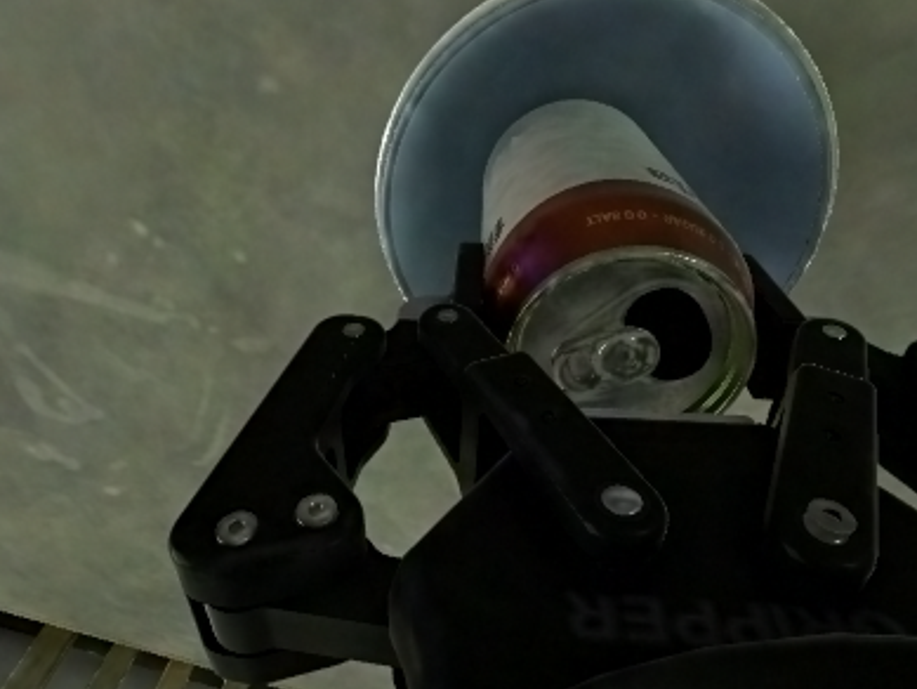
[request] Please check if the fingers are aligned to the bowl at (413, 83) within 4 centimetres.
[reply] no
[request] remaining fingertip advance to the bowl at (413, 83)? Give it in centimetres. A rough figure will do.
[reply] The bowl at (413, 83) is 4 centimetres ahead.
